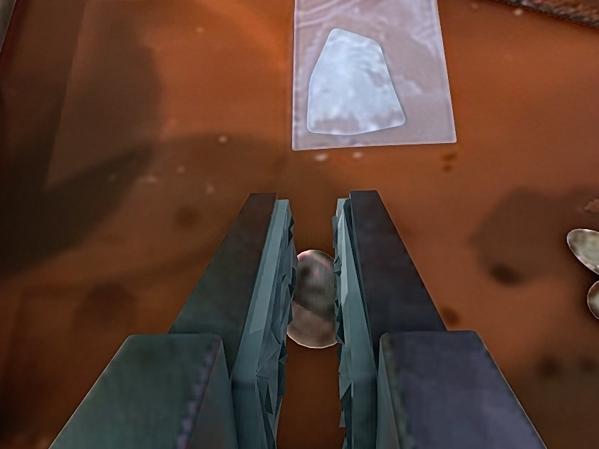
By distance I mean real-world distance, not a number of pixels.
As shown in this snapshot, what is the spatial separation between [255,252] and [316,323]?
2.5 centimetres

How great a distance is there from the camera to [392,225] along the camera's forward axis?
0.187 ft

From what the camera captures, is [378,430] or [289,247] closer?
[378,430]

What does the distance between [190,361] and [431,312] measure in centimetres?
2.3

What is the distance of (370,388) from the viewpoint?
0.034 meters

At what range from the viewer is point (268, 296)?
45 mm

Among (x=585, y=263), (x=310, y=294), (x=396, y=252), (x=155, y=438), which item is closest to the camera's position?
(x=155, y=438)

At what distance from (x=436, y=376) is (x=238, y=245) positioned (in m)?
0.033

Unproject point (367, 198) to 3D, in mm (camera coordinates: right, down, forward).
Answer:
(11, -4, 65)

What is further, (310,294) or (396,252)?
(310,294)

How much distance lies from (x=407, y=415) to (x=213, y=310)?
23mm

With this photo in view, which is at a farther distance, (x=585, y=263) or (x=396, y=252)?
(x=585, y=263)

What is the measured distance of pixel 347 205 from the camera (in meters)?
0.066

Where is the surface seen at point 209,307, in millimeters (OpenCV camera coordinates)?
(-9, 8, 43)

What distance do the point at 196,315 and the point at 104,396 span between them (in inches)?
0.59

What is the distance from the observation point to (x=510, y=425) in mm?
23

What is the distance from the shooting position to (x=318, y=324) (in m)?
0.071

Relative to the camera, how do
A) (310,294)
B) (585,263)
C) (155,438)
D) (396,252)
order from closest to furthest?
(155,438)
(396,252)
(310,294)
(585,263)

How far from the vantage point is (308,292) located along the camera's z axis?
74 millimetres

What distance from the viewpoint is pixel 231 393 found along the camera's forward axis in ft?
0.114

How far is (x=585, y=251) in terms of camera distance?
11.0 cm

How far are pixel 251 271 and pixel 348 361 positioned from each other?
16mm

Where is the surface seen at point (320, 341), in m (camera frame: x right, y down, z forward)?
(0.003, 0.019, 0.070)
